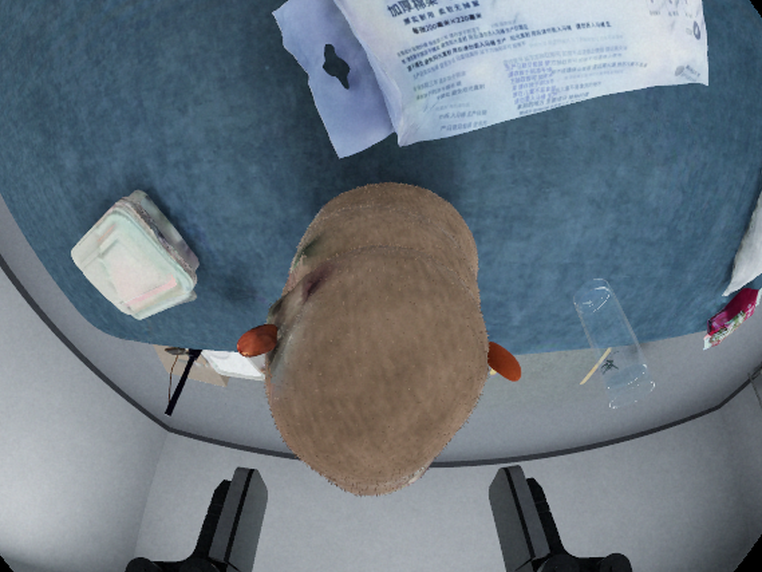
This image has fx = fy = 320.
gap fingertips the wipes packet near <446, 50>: 17.0 cm
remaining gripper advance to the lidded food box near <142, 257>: 19.5 cm
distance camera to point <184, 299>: 33.6 cm
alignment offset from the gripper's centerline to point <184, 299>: 22.8 cm left; 5.6 cm down
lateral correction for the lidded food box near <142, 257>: left
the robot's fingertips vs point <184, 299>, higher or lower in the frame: lower
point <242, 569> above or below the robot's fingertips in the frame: below
